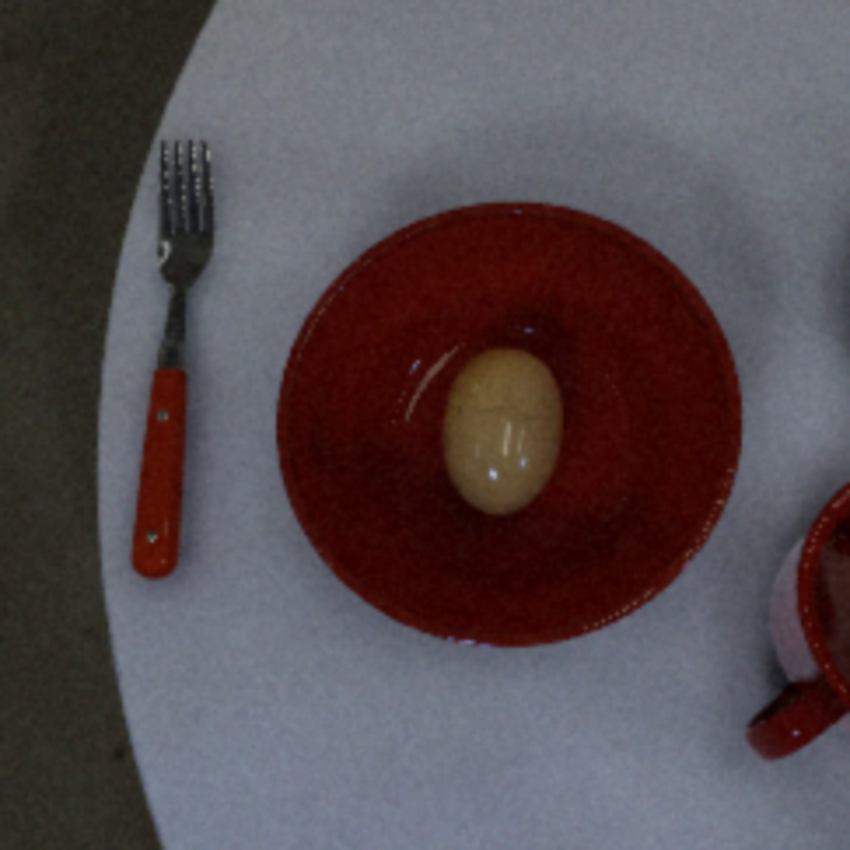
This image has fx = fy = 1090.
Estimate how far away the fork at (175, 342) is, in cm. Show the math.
Physical size ≈ 19.6 cm
Endpoints: (158, 580), (190, 140)
Size in pixels = √((190 - 158)² + (580 - 140)²) = 441 px
Depth = focal length × physical size / size in pixels = 1090 × 19.6 / 441 = 48.4 cm
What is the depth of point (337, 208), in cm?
48.3
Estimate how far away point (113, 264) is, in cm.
134.2
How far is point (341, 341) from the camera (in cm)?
42.1
